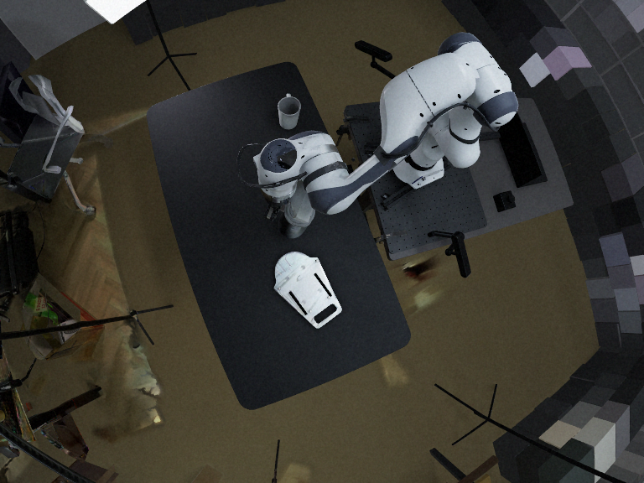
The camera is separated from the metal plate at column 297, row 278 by 111.2 cm.
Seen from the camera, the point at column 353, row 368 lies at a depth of 110.7 cm.
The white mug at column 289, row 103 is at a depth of 114.5 cm.
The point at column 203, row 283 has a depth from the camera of 108.5 cm.
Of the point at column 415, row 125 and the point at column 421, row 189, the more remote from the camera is the point at column 421, row 189.
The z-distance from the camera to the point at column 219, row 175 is 115.2 cm.
